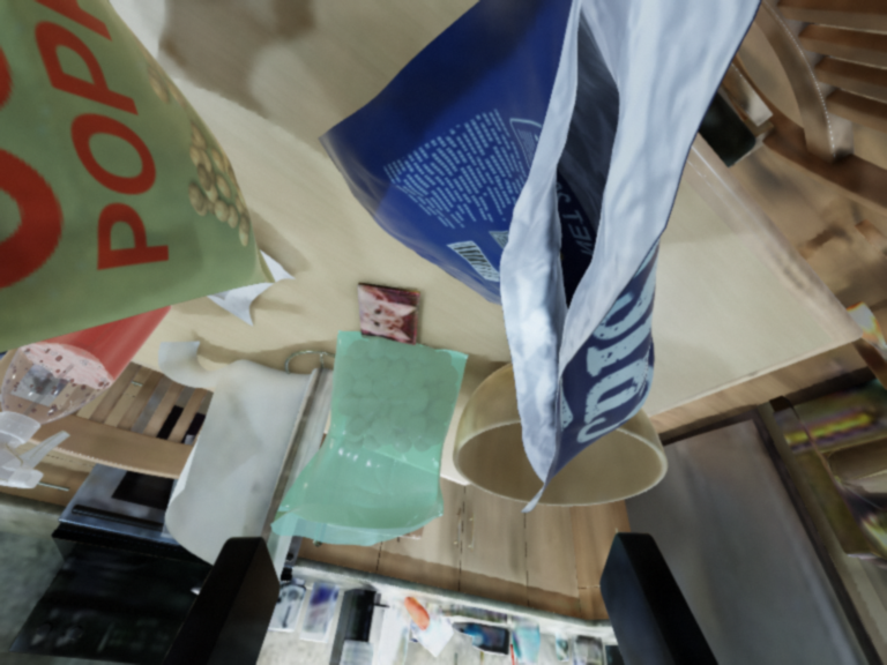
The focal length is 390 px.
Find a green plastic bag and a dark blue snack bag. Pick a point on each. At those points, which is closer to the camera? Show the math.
Green plastic bag: at (372, 405), depth ≈ 47.3 cm
Dark blue snack bag: at (590, 121), depth ≈ 16.6 cm
Comparison: 16.6 < 47.3
Answer: dark blue snack bag
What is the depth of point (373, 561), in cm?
174.7
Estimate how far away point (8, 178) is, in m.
0.102
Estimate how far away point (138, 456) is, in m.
0.734
